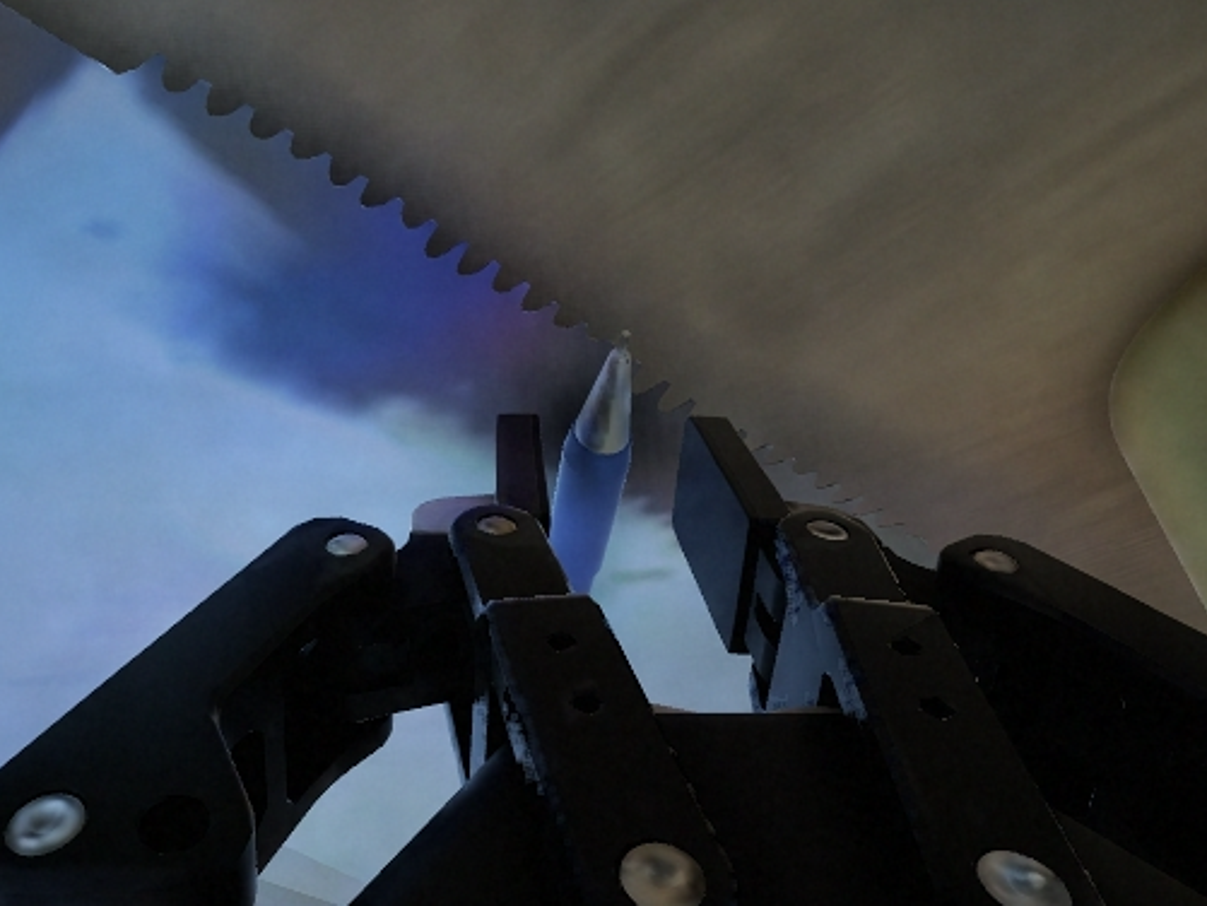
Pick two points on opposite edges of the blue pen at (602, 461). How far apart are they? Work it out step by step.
Actual span ~ 1.2 cm
Edges: (561, 451), (628, 468)
Span in the image = sqrt((628 - 561)**2 + (468 - 451)**2) = 69 px
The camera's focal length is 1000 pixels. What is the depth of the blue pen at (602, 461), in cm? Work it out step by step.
Distance from the camera = focal length * actual span / span in the image = 1000 * 1.2 / 69 = 17.4 cm
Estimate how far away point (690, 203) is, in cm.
16.5
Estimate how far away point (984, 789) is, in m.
0.078
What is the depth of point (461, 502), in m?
0.141
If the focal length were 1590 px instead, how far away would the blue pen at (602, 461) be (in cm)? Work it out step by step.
Distance from the camera = focal length * actual span / span in the image = 1590 * 1.2 / 69 = 27.7 cm
